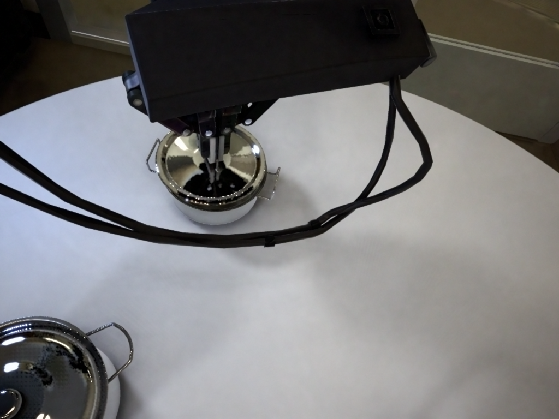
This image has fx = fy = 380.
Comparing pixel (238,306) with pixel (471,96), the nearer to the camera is pixel (238,306).
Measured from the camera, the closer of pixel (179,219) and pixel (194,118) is pixel (194,118).
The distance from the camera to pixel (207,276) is 13 in.
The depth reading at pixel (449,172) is 18 in.
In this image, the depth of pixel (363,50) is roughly 7 in.
